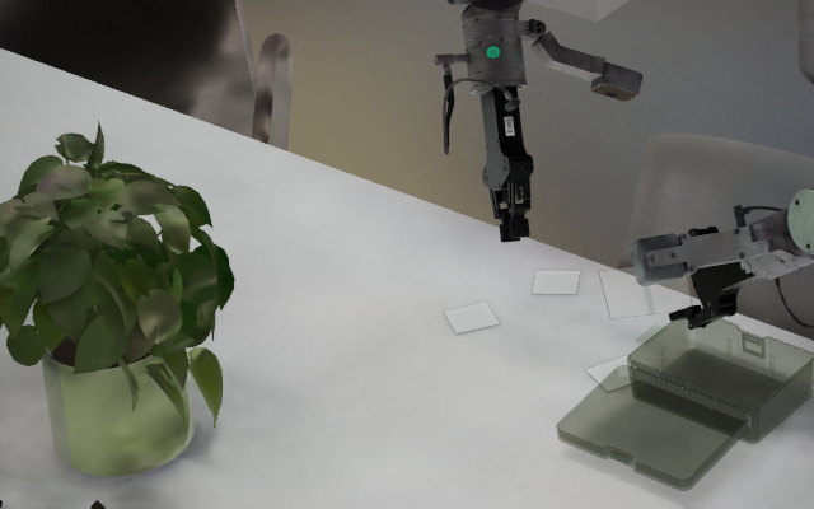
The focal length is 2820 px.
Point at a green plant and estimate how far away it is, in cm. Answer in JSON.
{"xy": [125, 351], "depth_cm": 266.1}
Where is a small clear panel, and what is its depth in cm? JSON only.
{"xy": [552, 283], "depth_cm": 302.9}
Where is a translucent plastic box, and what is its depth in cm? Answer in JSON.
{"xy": [729, 376], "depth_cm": 285.5}
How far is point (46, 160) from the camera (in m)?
2.776
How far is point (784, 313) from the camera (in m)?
2.975
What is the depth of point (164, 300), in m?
2.657
